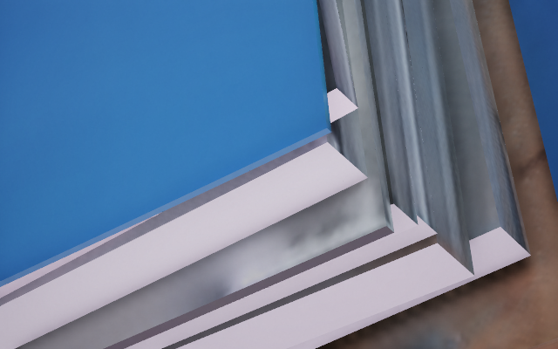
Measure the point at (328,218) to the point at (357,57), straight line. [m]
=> 0.062 m
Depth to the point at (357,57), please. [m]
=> 0.705 m
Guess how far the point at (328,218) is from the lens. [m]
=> 0.681 m
